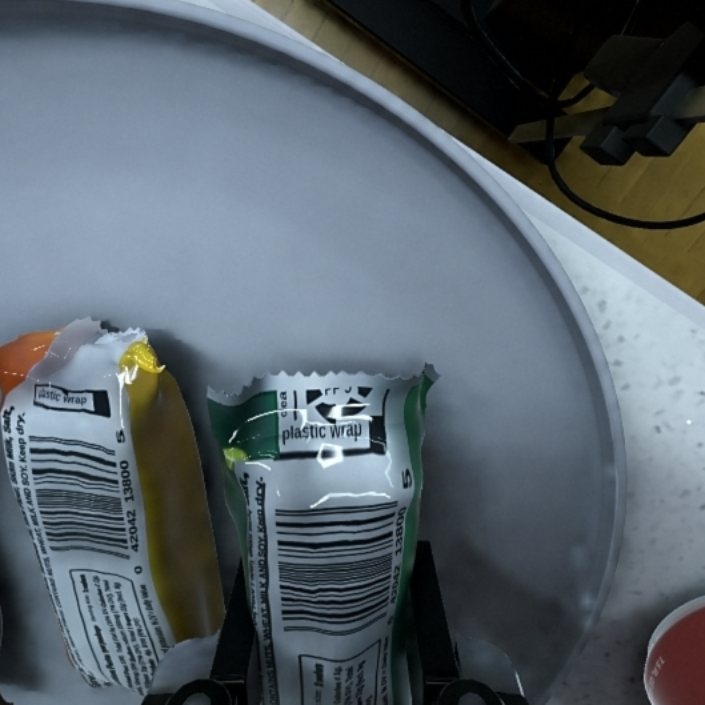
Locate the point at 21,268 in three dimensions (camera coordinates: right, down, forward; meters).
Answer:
(-0.082, -0.021, 0.123)

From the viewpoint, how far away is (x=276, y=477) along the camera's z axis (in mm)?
95

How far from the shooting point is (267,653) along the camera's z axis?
109mm

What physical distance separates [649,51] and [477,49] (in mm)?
606

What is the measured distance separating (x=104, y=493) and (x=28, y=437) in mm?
21

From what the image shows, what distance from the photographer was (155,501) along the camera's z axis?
118mm

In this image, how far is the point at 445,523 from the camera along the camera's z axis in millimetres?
154

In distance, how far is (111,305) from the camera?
0.413 ft

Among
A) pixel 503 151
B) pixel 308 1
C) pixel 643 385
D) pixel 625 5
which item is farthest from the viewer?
pixel 503 151

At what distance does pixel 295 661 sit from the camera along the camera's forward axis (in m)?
0.11

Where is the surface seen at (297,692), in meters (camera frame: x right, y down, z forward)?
(-0.012, 0.074, 0.114)

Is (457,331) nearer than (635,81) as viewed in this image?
Yes

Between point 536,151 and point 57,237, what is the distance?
867 mm

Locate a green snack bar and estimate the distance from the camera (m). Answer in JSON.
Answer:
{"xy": [352, 503], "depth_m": 0.097}

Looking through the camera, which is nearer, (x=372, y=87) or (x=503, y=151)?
(x=372, y=87)

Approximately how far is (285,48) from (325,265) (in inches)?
1.91

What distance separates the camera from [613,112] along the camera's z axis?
0.26 metres

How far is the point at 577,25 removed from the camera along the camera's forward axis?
0.31 m
